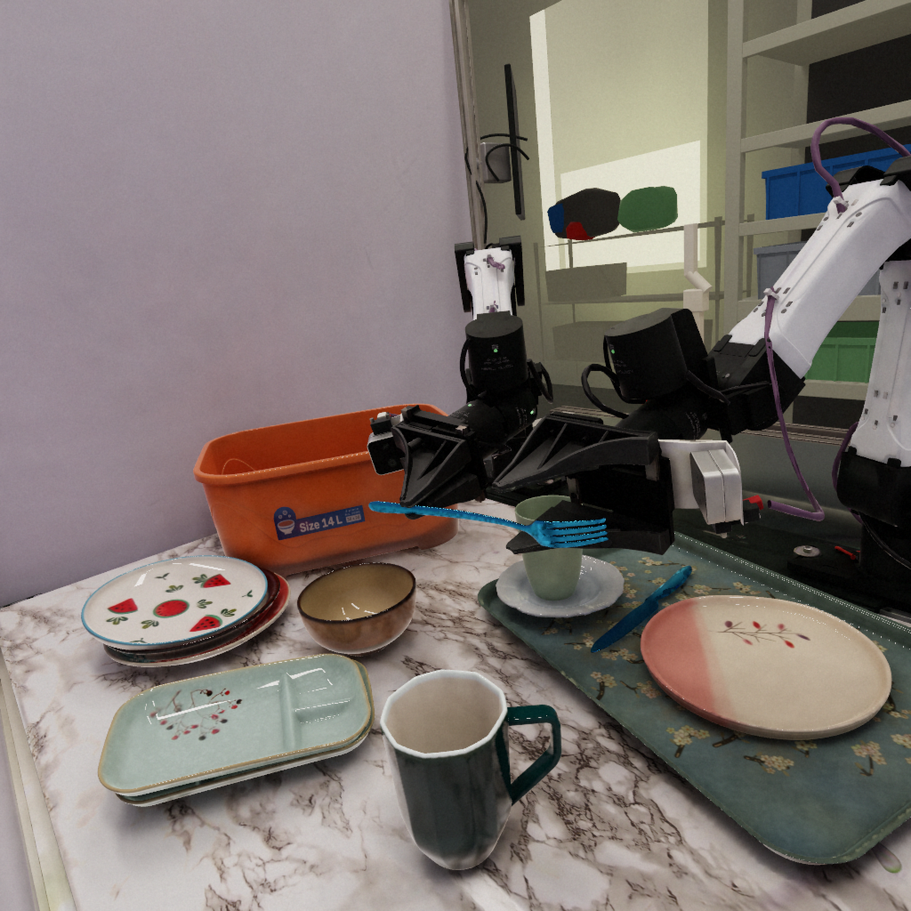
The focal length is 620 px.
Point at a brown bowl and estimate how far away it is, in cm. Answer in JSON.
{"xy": [364, 593], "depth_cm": 75.1}
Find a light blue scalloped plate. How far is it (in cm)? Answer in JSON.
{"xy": [602, 590], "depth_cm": 71.5}
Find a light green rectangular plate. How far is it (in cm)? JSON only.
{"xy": [259, 716], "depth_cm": 56.8}
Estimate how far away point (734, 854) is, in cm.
41.6
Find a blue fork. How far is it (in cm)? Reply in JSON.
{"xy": [544, 535], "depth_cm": 46.1}
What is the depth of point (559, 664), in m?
0.623
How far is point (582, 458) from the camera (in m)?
0.467
